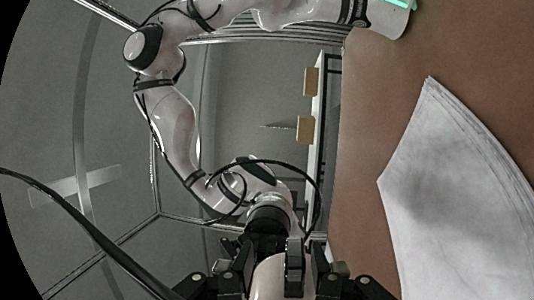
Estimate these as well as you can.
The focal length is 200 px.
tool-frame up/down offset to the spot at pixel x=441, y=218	0.05 metres down.
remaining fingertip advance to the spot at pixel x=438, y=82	0.17 metres.
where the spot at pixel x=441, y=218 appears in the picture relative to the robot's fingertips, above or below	Above.
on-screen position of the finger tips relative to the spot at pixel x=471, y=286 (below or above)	Above.
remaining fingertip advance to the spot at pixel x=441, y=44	0.16 metres.
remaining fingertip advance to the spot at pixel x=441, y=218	0.11 metres.
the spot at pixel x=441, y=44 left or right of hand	Right.
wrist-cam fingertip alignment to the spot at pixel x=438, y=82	0.29 metres to the right, 0.19 metres up.
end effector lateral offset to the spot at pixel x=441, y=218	0.26 metres to the right.
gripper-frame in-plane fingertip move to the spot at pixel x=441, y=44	0.30 metres to the right, 0.26 metres up.
